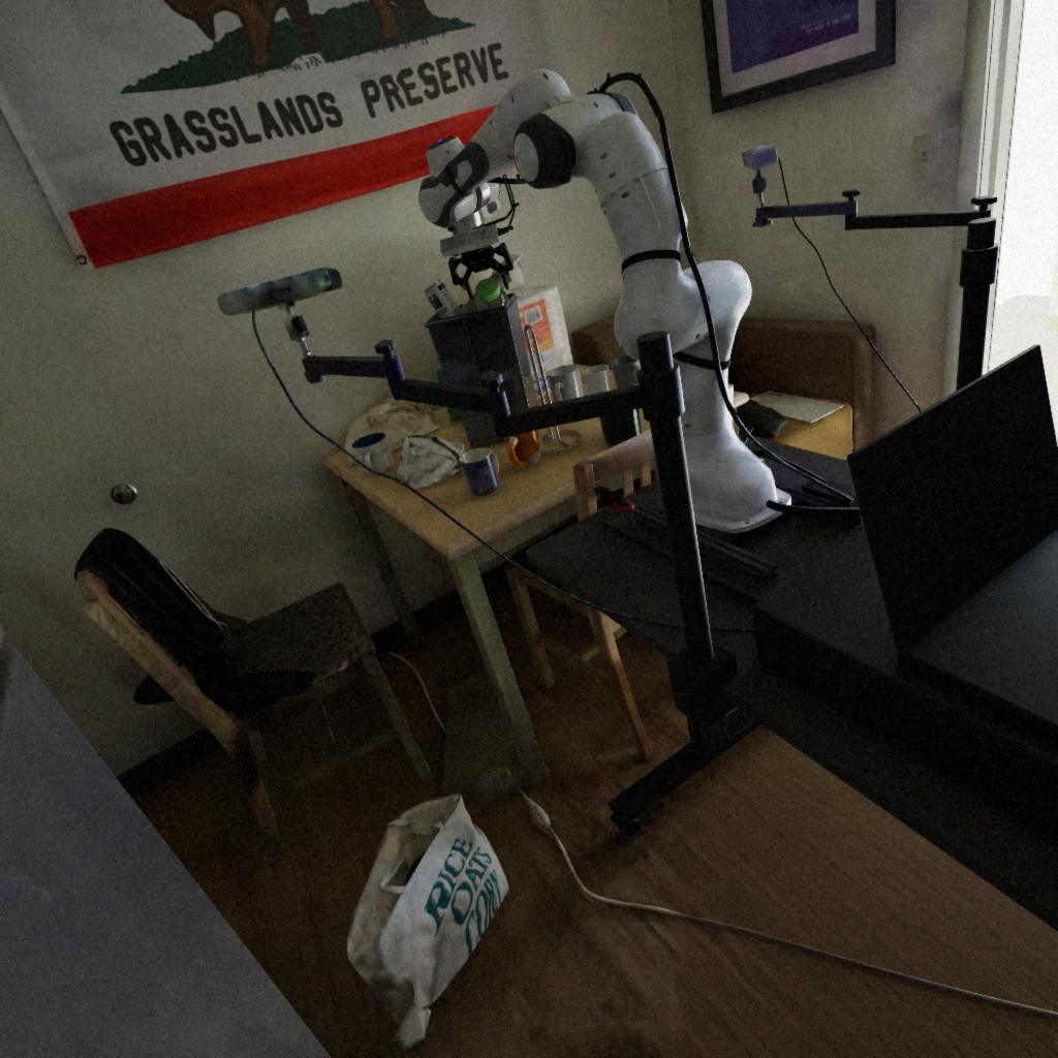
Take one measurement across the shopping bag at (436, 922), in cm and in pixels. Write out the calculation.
Actual size: about 26.3 cm
Edge pixels: (366, 883), (476, 945)
Apparent size = sqrt((476 - 366)^2 + (945 - 883)^2) = 126 px
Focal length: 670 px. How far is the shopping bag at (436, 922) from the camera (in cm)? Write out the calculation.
Depth = focal length * actual size / apparent size = 670 * 26.3 / 126 = 139.8 cm
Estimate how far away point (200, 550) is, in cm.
199.3
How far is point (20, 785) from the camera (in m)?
0.36
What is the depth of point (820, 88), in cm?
196.7
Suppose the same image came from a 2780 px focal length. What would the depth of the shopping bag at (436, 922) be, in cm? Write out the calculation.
Depth = focal length * actual size / apparent size = 2780 * 26.3 / 126 = 580.3 cm
